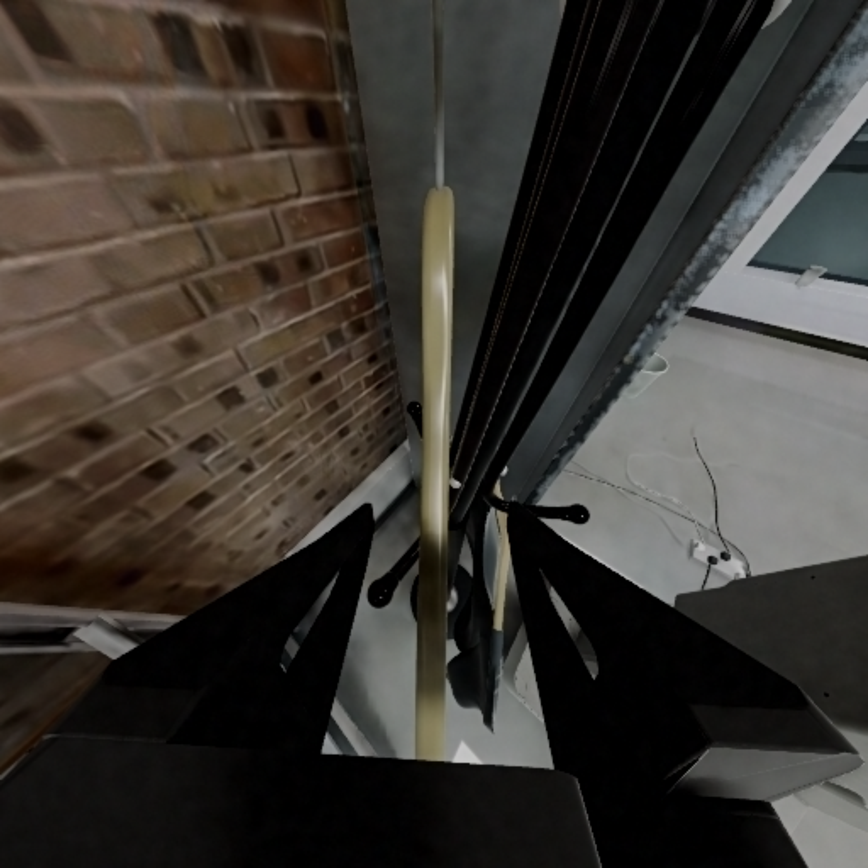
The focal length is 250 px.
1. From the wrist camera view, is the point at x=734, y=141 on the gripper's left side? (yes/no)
No
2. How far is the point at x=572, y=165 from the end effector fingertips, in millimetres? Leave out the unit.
130
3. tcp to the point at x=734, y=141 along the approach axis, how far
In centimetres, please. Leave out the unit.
25.9
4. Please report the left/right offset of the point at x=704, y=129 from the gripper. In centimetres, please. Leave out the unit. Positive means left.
-24.0
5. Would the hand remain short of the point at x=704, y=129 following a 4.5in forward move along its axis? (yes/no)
Yes
